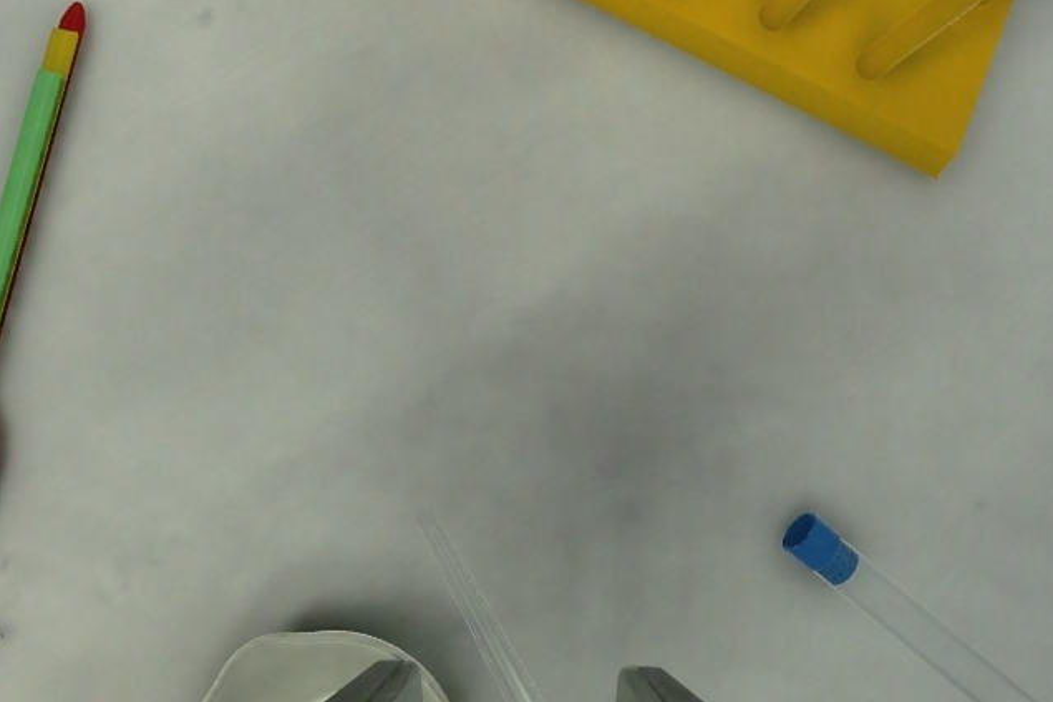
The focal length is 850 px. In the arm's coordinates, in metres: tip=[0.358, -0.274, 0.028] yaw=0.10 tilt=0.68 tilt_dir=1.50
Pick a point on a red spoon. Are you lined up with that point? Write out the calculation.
Red spoon: pixel (68, 22)
Going straight down, the gripper lands at: (468, 546)
Error right in the image ≈ -0.111 m
Error up in the image ≈ 0.141 m
Image right, in the arm's axes = (cos(yaw), sin(yaw)) = (cos(0.10), sin(0.10)) = (0.995, 0.100)
Image up, in the arm's axes = (-sin(yaw), cos(yaw)) = (-0.100, 0.995)
Move = error right * image right + error up * image up = -0.111 * (0.995, 0.100) + 0.141 * (-0.100, 0.995) = (-0.125, 0.129) m
Goal = tip + move = (0.358, -0.274) + (-0.125, 0.129) = (0.233, -0.145) m
Length of the move = sqrt((-0.125)^2 + 0.129^2) = 0.180 m
Lined up (within 0.02 m)? 0.180 >= 0.02, so no
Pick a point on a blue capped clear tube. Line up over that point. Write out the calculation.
Blue capped clear tube: pixel (951, 663)
Going straight down, the gripper lands at: (468, 546)
Error right in the image ≈ 0.129 m
Error up in the image ≈ -0.031 m
Image right, in the arm's axes = (cos(yaw), sin(yaw)) = (cos(0.10), sin(0.10)) = (0.995, 0.100)
Image up, in the arm's axes = (-sin(yaw), cos(yaw)) = (-0.100, 0.995)
Move = error right * image right + error up * image up = 0.129 * (0.995, 0.100) + (-0.031) * (-0.100, 0.995) = (0.131, -0.018) m
Goal = tip + move = (0.358, -0.274) + (0.131, -0.018) = (0.489, -0.292) m
Length of the move = sqrt(0.131^2 + (-0.018)^2) = 0.132 m
Lined up before the move (within 0.02 m)? 0.132 >= 0.02, so no
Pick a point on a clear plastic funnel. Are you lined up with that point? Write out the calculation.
Clear plastic funnel: pixel (514, 681)
Going straight down, the gripper lands at: (468, 546)
Error right in the image ≈ 0.010 m
Error up in the image ≈ -0.029 m
Image right, in the arm's axes = (cos(yaw), sin(yaw)) = (cos(0.10), sin(0.10)) = (0.995, 0.100)
Image up, in the arm's axes = (-sin(yaw), cos(yaw)) = (-0.100, 0.995)
Move = error right * image right + error up * image up = 0.010 * (0.995, 0.100) + (-0.029) * (-0.100, 0.995) = (0.013, -0.028) m
Goal = tip + move = (0.358, -0.274) + (0.013, -0.028) = (0.371, -0.302) m
Length of the move = sqrt(0.013^2 + (-0.028)^2) = 0.031 m
Lined up (within 0.02 m)? 0.031 >= 0.02, so no
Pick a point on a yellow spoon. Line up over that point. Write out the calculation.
Yellow spoon: pixel (63, 58)
Going straight down, the gripper lands at: (468, 546)
Error right in the image ≈ -0.111 m
Error up in the image ≈ 0.129 m
Image right, in the arm's axes = (cos(yaw), sin(yaw)) = (cos(0.10), sin(0.10)) = (0.995, 0.100)
Image up, in the arm's axes = (-sin(yaw), cos(yaw)) = (-0.100, 0.995)
Move = error right * image right + error up * image up = -0.111 * (0.995, 0.100) + 0.129 * (-0.100, 0.995) = (-0.123, 0.117) m
Goal = tip + move = (0.358, -0.274) + (-0.123, 0.117) = (0.235, -0.157) m
Length of the move = sqrt((-0.123)^2 + 0.117^2) = 0.170 m
Lined up before the move (within 0.02 m)? 0.170 >= 0.02, so no
